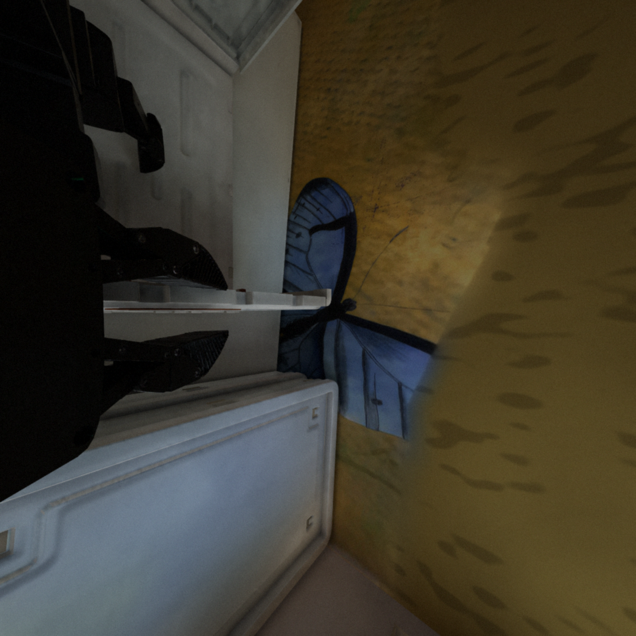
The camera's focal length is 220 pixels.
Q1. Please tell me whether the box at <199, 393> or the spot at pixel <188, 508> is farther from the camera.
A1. It would be the box at <199, 393>.

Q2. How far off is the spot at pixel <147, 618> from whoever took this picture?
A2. 240mm or so.

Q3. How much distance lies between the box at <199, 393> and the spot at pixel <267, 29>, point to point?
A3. About 605mm, straight-line.

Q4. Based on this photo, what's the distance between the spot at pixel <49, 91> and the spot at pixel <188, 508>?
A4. Just about 394mm.

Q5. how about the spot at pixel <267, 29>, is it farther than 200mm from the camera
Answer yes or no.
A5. Yes.

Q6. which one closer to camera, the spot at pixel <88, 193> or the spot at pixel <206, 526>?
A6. I'd say the spot at pixel <88, 193>.

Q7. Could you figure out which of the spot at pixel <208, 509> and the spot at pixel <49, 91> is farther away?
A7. The spot at pixel <208, 509>.

